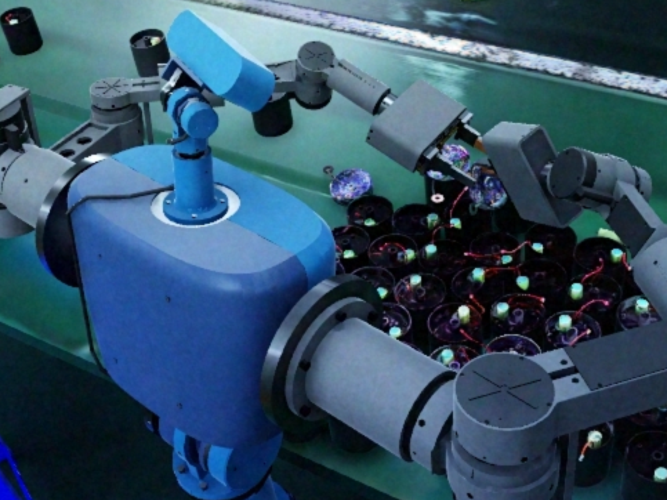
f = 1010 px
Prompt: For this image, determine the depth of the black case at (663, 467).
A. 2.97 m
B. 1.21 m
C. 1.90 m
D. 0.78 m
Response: B

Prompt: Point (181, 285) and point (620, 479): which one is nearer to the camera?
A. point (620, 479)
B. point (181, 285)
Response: B

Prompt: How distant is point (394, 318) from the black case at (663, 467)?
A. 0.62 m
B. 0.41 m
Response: B

